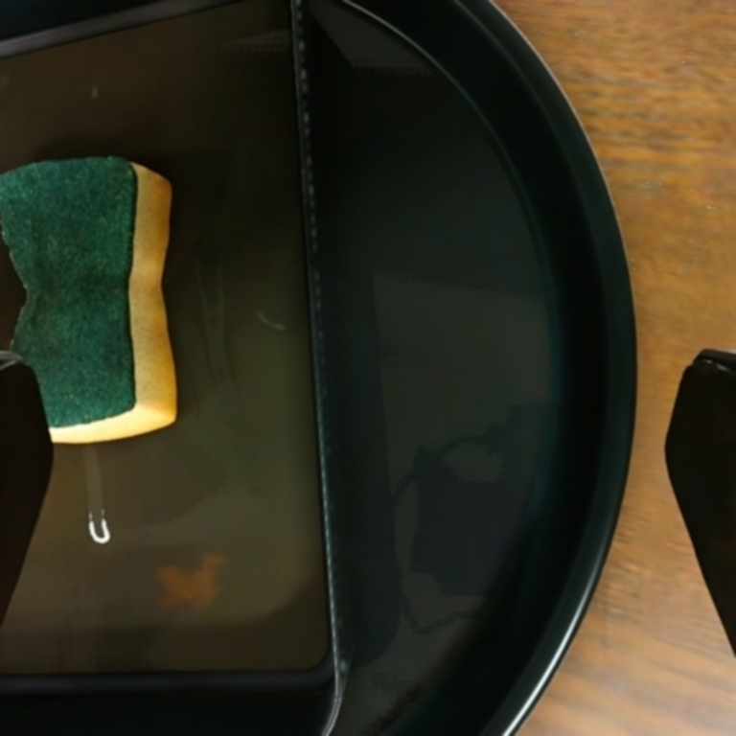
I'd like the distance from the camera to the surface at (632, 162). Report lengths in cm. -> about 21.2 cm
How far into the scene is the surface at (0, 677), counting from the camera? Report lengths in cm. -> about 22.1 cm
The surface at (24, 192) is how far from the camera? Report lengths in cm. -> about 22.1 cm
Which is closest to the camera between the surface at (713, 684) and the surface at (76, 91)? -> the surface at (713, 684)
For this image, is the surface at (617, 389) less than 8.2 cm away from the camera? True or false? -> false
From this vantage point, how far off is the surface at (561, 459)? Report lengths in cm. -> about 19.6 cm
